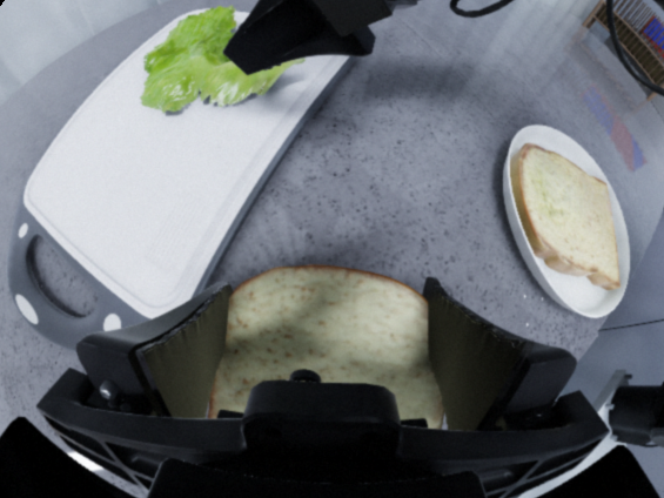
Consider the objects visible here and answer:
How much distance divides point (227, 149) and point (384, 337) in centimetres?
15.1

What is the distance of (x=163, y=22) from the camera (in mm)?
235

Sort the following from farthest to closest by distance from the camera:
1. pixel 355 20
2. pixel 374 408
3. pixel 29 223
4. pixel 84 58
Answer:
pixel 84 58 → pixel 29 223 → pixel 355 20 → pixel 374 408

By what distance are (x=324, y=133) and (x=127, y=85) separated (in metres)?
0.202

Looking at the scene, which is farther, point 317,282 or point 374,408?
point 317,282

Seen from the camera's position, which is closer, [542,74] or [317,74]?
[317,74]

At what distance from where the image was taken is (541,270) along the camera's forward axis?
15.5cm

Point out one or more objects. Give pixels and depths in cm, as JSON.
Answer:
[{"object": "white plate", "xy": [576, 296], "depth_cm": 17.2}, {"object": "green lettuce", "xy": [203, 42], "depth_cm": 18.9}]

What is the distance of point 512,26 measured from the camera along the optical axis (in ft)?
1.025

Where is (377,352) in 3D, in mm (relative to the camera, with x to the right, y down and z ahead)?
(19, 44, 115)

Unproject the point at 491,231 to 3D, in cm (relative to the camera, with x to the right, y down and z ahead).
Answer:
(11.6, -1.2, 18.4)

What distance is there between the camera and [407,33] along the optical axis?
250mm

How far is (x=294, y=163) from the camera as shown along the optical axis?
18.5 centimetres

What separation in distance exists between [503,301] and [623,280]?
15.6 centimetres

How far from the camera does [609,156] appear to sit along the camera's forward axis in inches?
9.51

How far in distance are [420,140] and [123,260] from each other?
0.740ft

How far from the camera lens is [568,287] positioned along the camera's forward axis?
0.173 metres

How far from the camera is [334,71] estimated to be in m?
0.205
